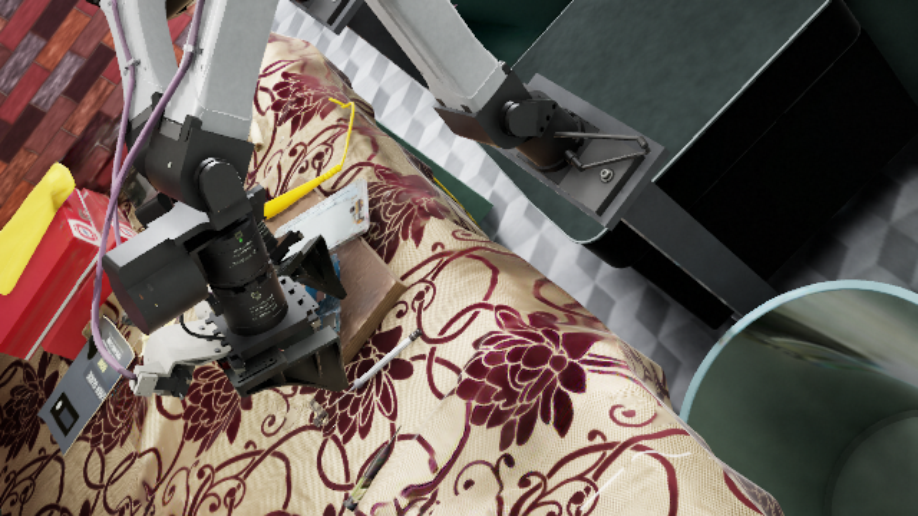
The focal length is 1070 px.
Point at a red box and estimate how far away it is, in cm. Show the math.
Position in the image: (30, 303)
Edges: (27, 262), (74, 294)
Size in pixels = sqrt((74 - 27)**2 + (294 - 262)**2) = 57 px
Physical size ~ 9.0 cm
Distance = focal length * physical size / size in pixels = 1070 * 9.0 / 57 = 168.9 cm
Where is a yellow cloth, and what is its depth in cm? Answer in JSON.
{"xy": [49, 188], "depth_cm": 164.7}
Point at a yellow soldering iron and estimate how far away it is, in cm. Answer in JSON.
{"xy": [287, 201], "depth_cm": 141.0}
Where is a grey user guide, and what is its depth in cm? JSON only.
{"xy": [68, 409], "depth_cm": 160.9}
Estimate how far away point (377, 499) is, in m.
1.109
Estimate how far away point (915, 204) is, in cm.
160.0
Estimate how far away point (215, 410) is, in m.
1.379
